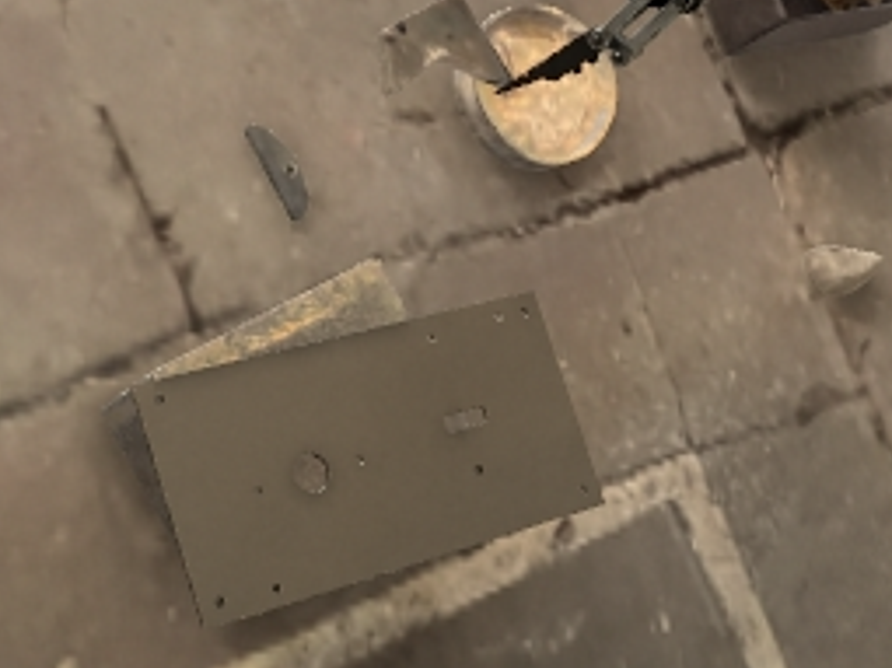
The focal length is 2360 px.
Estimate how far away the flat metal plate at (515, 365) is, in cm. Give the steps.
Actual span ≈ 10.9 cm
Opposite edges: (334, 336), (403, 566)
Span in pixels = √((403 − 334)² + (566 − 336)²) = 240 px
Distance = focal length × actual span ÷ span in pixels = 2360 × 10.9 ÷ 240 = 107.2 cm
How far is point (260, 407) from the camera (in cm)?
105.2
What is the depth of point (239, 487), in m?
1.033
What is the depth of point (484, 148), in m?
1.253
